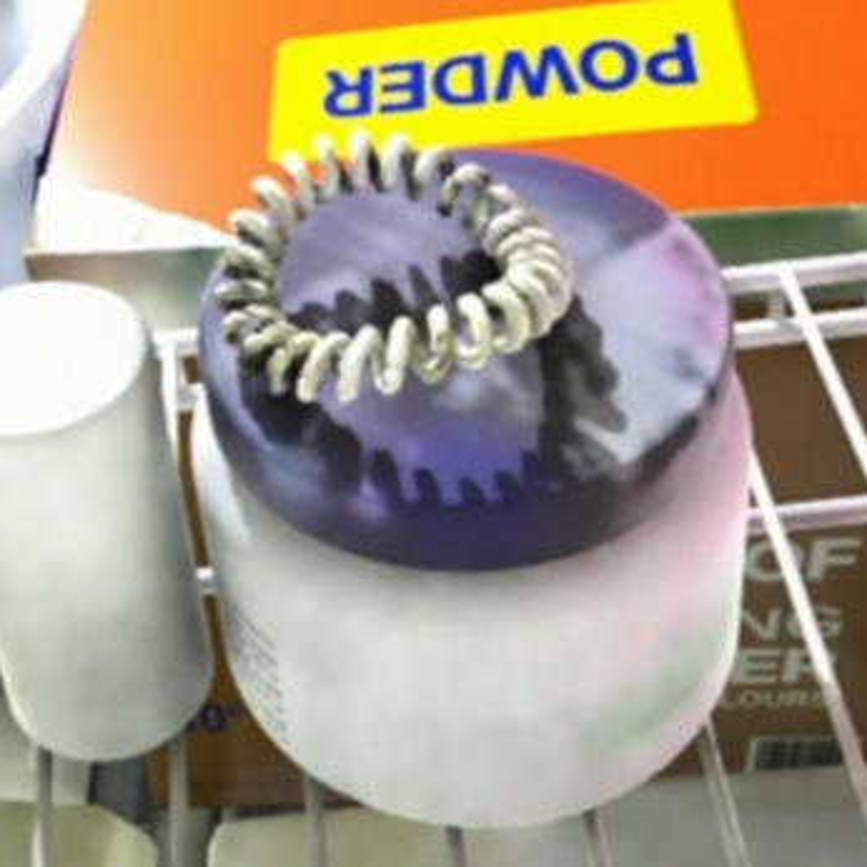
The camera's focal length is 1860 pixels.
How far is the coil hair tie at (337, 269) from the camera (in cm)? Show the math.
True size ≈ 6.1 cm
Edges: (213, 302), (541, 216)
Size in the image = √((541 − 213)² + (302 − 216)²) = 339 px
Depth = focal length × true size ÷ size in the image = 1860 × 6.1 ÷ 339 = 33.5 cm
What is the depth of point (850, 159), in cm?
53.3
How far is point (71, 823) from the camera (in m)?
0.607
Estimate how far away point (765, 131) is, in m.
0.546
